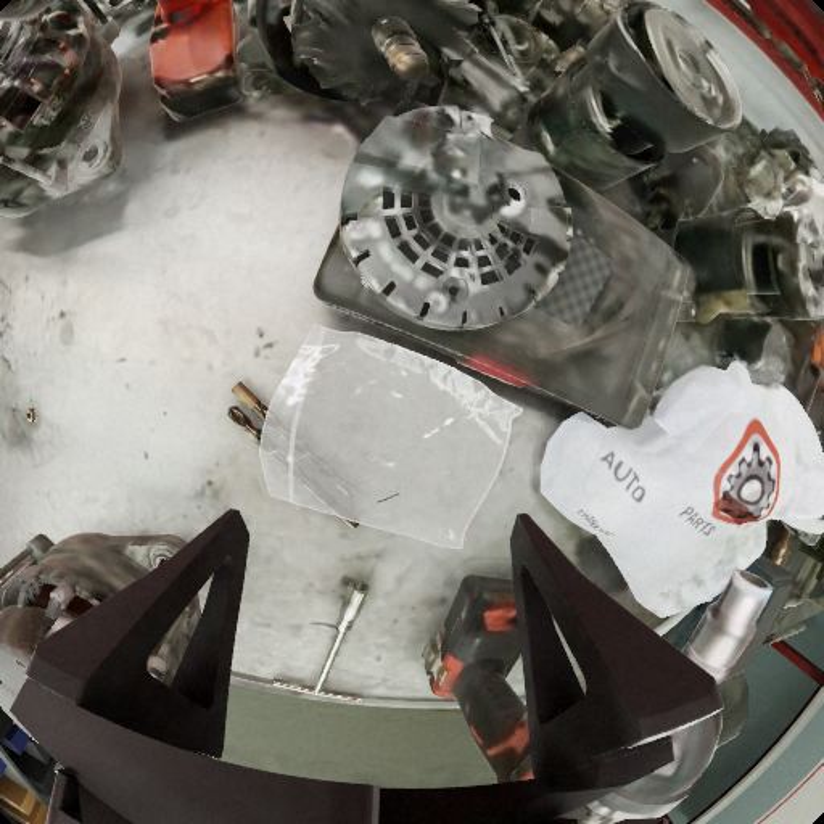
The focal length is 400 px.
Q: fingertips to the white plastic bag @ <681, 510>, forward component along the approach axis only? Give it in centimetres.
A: ~5.9 cm.
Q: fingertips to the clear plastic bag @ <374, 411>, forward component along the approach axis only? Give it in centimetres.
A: ~12.1 cm.
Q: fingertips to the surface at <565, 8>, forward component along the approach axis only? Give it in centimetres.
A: ~19.3 cm.
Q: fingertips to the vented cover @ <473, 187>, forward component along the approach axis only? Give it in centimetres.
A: ~10.4 cm.
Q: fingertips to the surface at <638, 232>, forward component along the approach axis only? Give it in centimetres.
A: ~14.6 cm.
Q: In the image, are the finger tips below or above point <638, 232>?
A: Below.
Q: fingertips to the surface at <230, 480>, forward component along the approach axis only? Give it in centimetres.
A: ~9.4 cm.
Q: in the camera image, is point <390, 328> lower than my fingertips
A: No.
